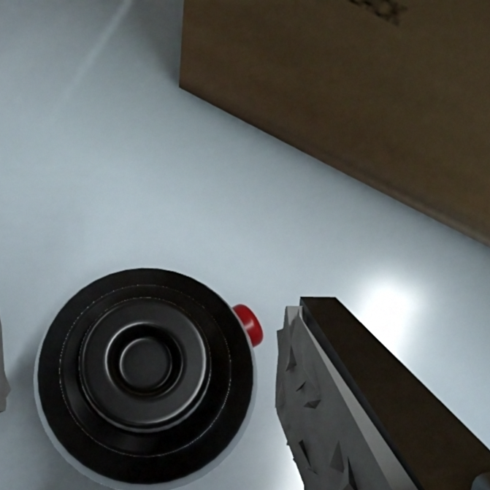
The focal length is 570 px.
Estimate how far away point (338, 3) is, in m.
0.109
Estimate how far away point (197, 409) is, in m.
0.087
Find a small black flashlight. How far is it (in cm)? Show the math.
Location: (161, 357)
Edges: (110, 487), (181, 273)
Size in pixels = √((181 − 110)² + (487 − 273)²) = 225 px
Real size ≈ 3.7 cm
Depth = focal length × real size ÷ size in pixels = 570 × 3.7 ÷ 225 = 9.4 cm
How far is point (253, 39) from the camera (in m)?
0.133
